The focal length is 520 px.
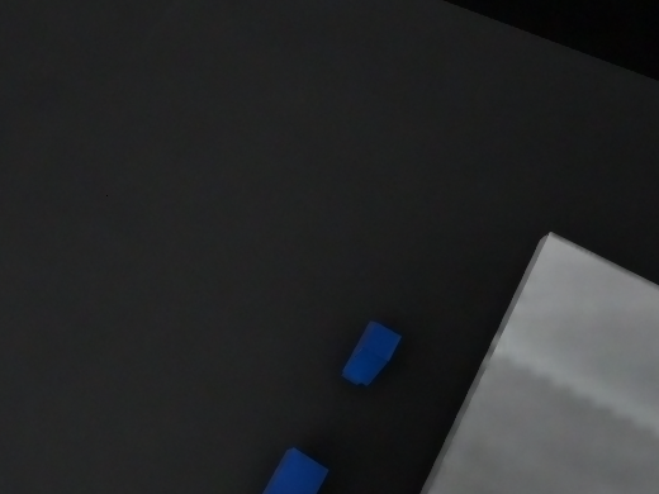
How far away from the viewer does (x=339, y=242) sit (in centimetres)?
20.9

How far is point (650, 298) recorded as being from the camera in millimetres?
218

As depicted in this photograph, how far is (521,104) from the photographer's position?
0.838 ft

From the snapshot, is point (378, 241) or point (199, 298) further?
point (378, 241)

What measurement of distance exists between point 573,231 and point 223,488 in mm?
168

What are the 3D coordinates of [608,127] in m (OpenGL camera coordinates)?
(0.113, 0.049, -0.258)

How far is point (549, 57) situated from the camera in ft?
0.886

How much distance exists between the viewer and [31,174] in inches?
7.64

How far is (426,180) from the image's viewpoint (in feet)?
0.753

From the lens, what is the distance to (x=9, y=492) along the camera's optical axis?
146mm

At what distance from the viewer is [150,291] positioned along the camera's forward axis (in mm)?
185

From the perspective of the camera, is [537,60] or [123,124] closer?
[123,124]

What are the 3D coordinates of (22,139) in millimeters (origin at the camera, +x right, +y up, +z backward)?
(-130, 46, -200)

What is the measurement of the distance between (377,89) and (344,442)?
0.152 meters

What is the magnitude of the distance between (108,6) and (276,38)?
0.082 meters

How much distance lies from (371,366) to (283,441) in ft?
0.132

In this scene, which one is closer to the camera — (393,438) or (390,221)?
(393,438)
